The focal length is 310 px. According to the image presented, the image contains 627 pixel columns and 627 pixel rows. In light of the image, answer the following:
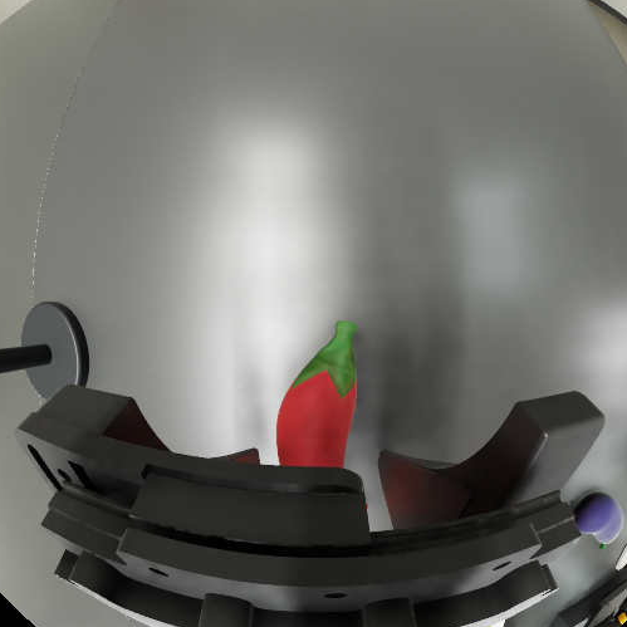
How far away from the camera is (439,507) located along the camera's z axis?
0.241 feet

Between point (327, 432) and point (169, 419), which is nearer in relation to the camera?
point (327, 432)

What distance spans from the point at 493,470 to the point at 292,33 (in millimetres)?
259

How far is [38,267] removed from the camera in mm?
161

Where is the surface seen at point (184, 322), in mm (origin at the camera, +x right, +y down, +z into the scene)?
(-71, 6, 159)

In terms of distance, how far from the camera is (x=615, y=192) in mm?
151

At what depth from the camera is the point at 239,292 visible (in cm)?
15.8

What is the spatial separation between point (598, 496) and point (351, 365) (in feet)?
0.805

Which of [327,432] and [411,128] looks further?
[411,128]

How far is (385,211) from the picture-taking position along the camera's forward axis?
0.512ft

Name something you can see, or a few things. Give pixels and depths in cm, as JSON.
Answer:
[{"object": "purple eggplant", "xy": [598, 507], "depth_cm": 13.2}, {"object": "red chilli", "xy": [328, 390], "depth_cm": 13.1}]

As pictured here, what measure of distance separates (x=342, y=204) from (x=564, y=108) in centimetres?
21.7

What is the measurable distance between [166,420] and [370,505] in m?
0.130

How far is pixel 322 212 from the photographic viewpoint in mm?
157

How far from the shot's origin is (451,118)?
0.153m

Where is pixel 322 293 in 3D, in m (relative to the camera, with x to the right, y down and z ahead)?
(0.004, -0.010, 0.158)

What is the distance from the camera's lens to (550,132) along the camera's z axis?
15.1 cm

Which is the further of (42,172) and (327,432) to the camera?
(42,172)
